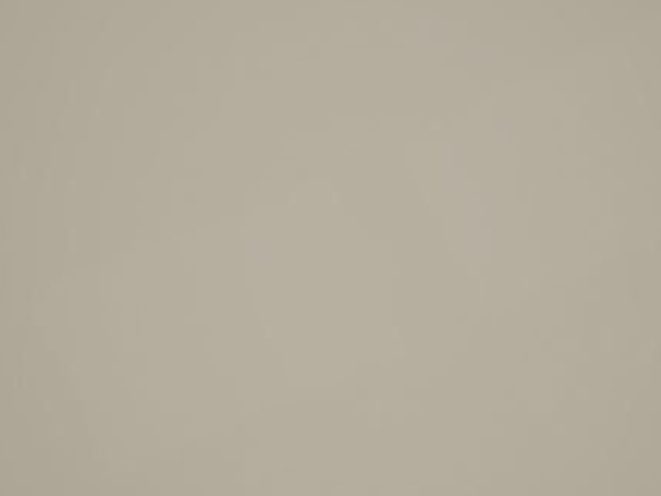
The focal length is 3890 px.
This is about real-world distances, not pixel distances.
the spot at pixel 133,129 / the spot at pixel 644,230 distance - 14.0 cm.
camera-to-spot at pixel 435,308 distance - 103.7 cm.
the spot at pixel 26,378 observed depth - 103.0 cm.
depth of the spot at pixel 507,35 - 102.4 cm.
depth to the spot at pixel 136,164 - 102.1 cm.
depth to the spot at pixel 133,129 - 101.9 cm.
